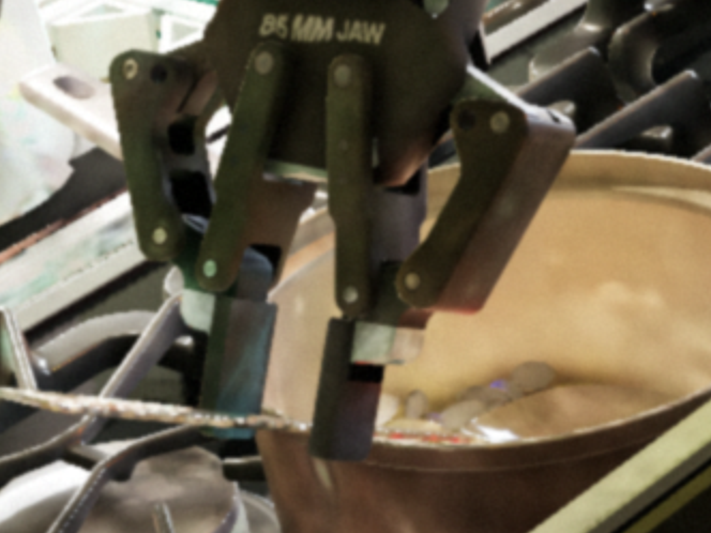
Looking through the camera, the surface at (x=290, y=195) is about 0.9 meters away.
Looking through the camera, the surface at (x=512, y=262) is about 1.1 meters away.
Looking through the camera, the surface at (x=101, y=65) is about 1.8 meters away.
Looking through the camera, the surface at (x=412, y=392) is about 1.1 meters away.
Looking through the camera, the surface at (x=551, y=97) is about 1.4 meters away.
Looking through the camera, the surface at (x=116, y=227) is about 1.6 meters away.
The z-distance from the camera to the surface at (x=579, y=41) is 1.5 meters.
